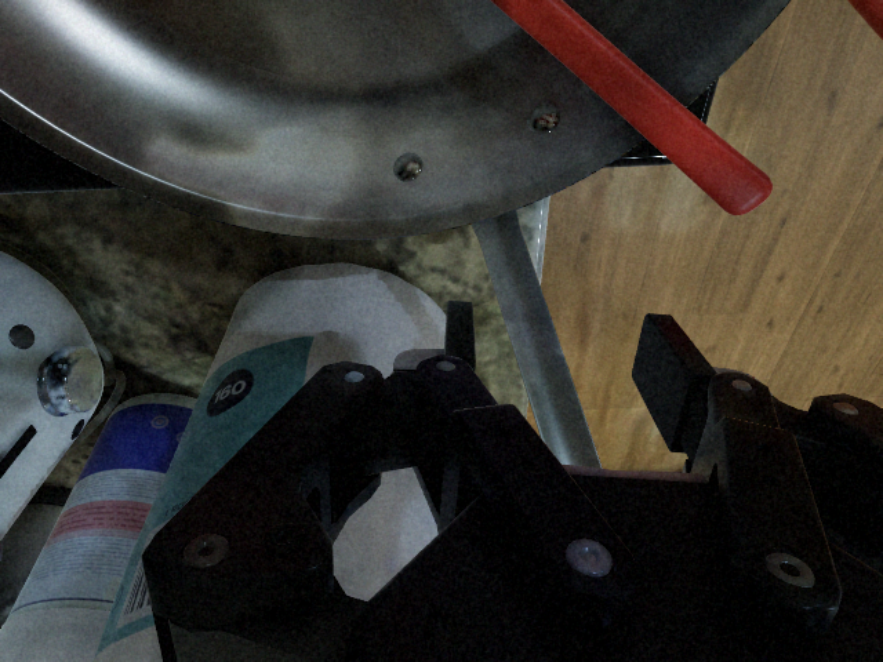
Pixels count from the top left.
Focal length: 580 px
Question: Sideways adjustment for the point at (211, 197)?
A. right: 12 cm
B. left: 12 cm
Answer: B

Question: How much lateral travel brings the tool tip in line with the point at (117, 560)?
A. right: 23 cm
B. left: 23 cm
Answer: B

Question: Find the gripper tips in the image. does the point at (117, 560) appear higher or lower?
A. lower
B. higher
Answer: A

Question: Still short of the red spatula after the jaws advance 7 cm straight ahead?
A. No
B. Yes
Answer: A

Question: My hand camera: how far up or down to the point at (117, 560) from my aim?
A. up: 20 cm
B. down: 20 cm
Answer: B

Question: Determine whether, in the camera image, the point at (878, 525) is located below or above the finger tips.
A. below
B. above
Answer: A

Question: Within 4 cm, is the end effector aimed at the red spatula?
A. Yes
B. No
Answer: B

